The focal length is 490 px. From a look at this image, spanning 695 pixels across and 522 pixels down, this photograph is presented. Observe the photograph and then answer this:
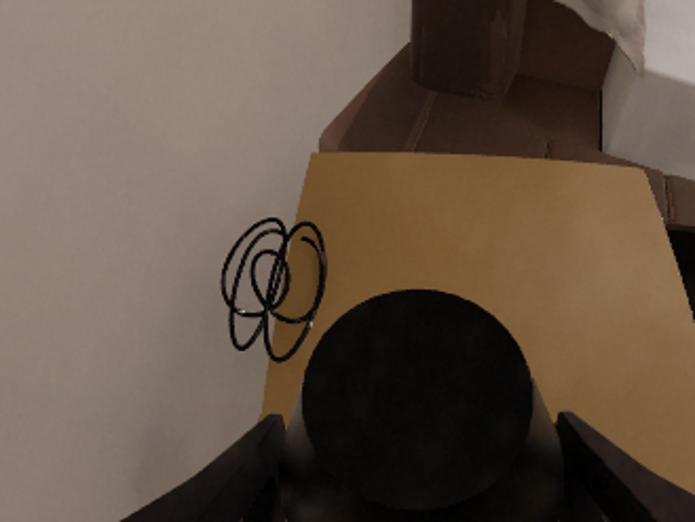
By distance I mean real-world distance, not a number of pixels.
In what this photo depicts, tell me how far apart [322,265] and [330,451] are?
40.9cm

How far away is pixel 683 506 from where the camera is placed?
2.12 inches

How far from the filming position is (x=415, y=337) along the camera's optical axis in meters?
0.051

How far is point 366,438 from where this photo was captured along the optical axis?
0.151ft

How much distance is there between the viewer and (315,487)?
52mm

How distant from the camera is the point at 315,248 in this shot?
472 millimetres

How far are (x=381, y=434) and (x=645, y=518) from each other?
0.151 ft

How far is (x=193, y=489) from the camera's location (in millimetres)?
73

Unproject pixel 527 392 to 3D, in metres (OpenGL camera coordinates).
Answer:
(0.018, -0.013, -0.046)

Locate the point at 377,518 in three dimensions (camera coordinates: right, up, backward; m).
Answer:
(0.002, -0.026, -0.045)

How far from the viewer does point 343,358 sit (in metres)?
0.051

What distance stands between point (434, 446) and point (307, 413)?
0.013 meters

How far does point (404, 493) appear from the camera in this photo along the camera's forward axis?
0.140 ft
